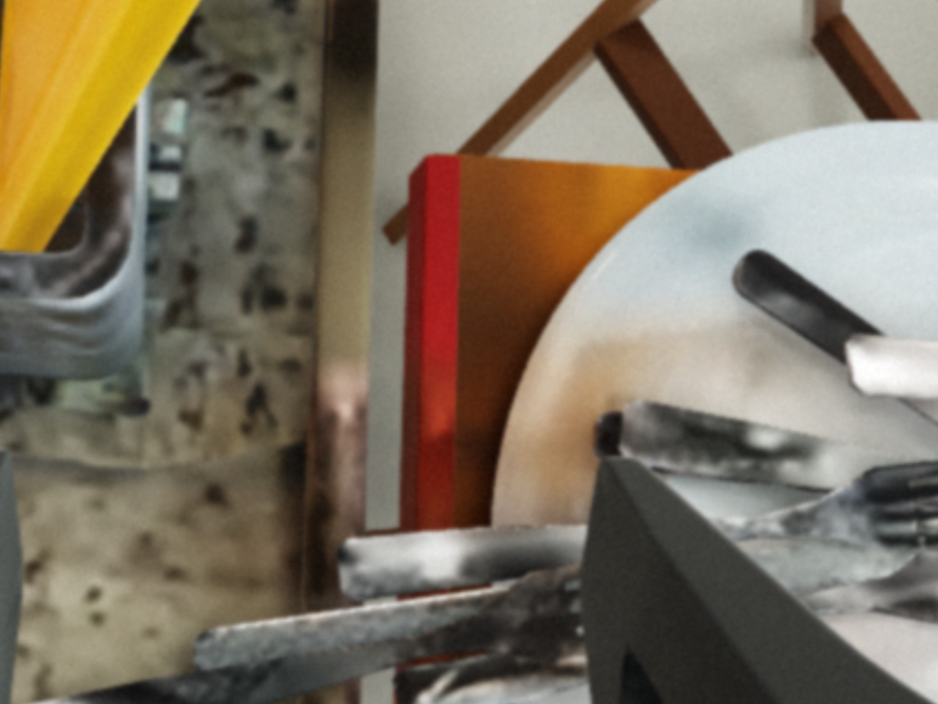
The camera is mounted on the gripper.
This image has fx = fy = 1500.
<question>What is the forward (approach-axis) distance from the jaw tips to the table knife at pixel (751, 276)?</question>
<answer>About 26.8cm.</answer>
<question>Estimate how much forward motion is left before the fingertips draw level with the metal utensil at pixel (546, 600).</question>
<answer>About 19.9cm.</answer>
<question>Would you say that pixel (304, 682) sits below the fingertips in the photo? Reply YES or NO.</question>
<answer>YES.</answer>
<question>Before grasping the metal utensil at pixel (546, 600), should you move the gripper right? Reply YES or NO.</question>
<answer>YES.</answer>
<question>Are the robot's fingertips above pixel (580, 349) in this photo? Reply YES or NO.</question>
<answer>NO.</answer>
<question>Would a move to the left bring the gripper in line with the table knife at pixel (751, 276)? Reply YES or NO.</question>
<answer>NO.</answer>
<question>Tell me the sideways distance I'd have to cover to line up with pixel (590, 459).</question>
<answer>Right 8.5cm.</answer>
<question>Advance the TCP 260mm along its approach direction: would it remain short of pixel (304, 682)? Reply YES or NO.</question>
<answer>NO.</answer>
